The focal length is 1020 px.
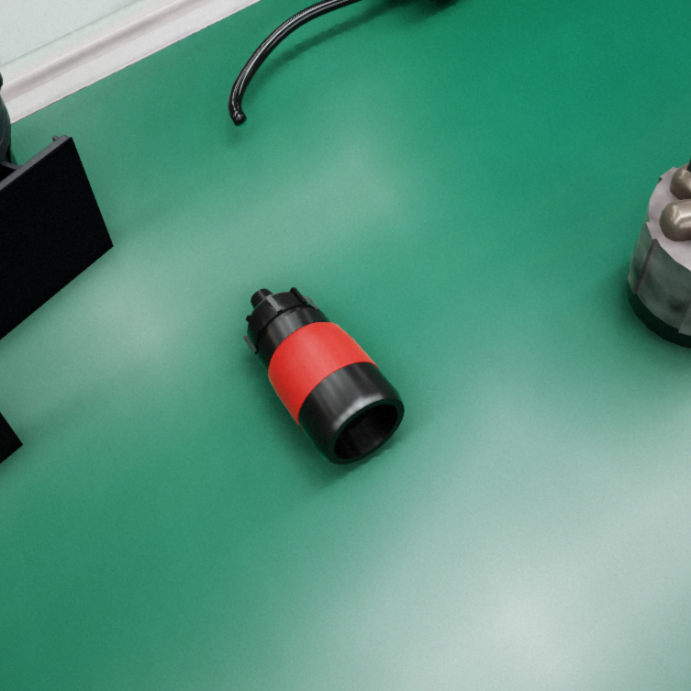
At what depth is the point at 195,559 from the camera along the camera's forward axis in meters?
0.373

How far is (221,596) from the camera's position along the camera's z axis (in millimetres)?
366

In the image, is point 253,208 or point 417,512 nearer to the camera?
point 417,512

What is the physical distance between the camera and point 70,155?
0.395 metres

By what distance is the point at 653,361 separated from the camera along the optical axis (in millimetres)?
409

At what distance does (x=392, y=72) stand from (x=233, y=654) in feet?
0.940

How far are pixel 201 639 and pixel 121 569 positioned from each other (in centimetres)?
4.0

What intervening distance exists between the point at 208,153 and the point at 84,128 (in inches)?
2.49

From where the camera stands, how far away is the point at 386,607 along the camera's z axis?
0.361 meters

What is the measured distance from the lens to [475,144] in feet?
1.549

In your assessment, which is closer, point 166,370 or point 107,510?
point 107,510

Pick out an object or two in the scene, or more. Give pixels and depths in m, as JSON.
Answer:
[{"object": "cable", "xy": [296, 19], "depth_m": 0.490}]

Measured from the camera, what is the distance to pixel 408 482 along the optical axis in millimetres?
386

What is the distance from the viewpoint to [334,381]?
367mm

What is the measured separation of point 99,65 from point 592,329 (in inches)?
10.84

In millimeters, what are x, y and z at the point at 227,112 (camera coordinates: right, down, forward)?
(-57, -112, 489)

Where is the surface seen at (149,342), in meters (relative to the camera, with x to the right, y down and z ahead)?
(-0.081, -0.001, 0.423)

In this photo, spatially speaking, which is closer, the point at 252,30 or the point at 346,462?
the point at 346,462
